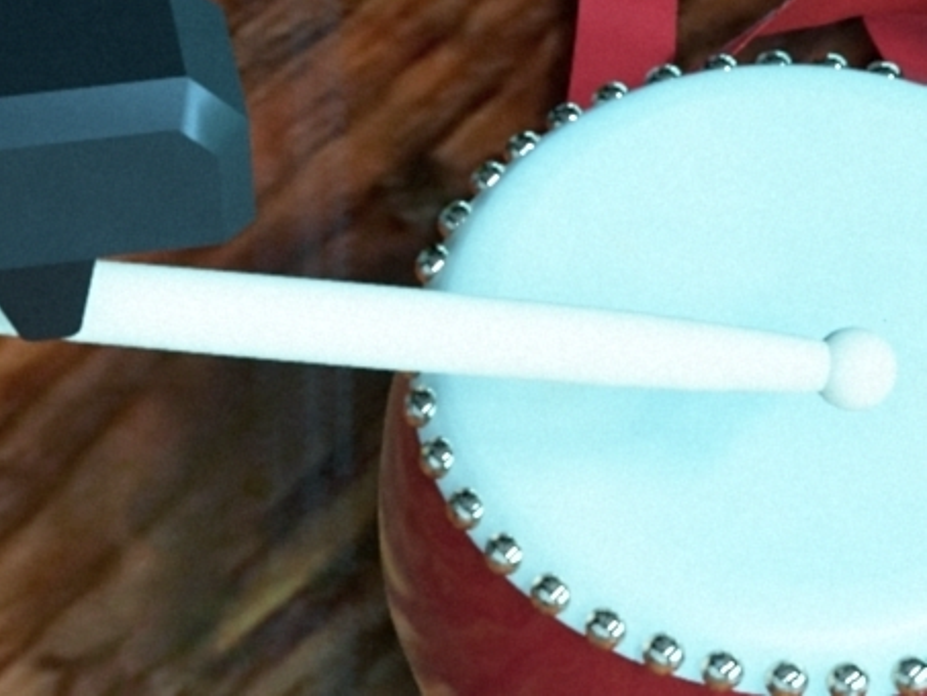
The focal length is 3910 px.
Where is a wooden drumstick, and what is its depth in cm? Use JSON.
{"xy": [443, 334], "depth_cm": 72.1}
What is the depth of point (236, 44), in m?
1.021
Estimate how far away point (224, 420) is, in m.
0.942
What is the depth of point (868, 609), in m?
0.760
